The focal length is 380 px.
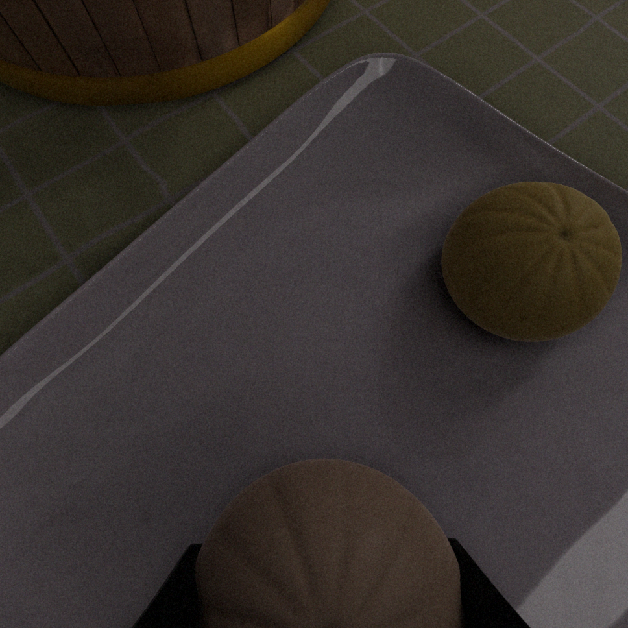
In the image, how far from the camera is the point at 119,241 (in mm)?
154

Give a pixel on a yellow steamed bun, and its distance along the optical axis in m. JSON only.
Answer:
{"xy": [499, 243], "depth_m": 0.115}

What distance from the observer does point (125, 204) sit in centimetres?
16.0

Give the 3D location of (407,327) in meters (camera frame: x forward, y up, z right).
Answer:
(0.140, -0.005, 0.034)

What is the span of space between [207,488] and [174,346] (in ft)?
0.161

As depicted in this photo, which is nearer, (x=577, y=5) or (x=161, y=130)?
(x=161, y=130)

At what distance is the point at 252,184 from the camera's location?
0.150 m

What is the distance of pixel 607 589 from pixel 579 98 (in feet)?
0.666

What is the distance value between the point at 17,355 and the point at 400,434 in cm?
12.4

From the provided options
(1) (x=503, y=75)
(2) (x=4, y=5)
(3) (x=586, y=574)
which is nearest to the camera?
(3) (x=586, y=574)

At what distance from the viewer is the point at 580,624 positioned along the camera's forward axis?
111mm

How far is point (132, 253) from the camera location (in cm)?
13.2

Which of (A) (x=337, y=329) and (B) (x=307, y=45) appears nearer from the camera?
(A) (x=337, y=329)

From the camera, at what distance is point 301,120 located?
152 mm

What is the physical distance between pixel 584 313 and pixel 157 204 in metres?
0.162

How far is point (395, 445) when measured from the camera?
0.415 feet

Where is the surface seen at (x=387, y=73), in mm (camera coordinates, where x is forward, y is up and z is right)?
(154, 97, 30)

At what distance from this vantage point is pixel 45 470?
11.5 centimetres
